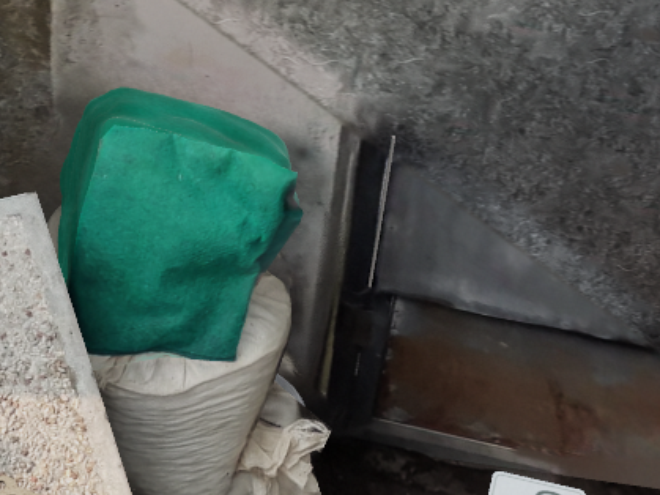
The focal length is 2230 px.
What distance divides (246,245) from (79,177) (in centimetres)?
24.8

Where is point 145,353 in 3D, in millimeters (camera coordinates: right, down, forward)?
(-240, 139, 2902)

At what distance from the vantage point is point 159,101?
2945mm

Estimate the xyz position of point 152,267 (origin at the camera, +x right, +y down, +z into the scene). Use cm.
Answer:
(-22.5, 2.5, 281.3)

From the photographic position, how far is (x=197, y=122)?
2.923 m

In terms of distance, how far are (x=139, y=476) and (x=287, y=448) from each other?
0.222 metres

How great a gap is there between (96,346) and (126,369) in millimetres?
73

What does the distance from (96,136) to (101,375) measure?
0.311 m

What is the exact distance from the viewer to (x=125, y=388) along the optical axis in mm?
2893

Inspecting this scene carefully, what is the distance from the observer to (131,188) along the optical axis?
9.183 feet

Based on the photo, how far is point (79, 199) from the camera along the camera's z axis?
2873mm

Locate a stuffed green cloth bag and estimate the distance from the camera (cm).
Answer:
(194, 213), 280.3 cm

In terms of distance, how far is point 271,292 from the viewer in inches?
120.55

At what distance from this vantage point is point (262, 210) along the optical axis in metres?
2.833

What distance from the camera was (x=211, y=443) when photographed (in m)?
2.955

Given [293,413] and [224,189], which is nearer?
[224,189]
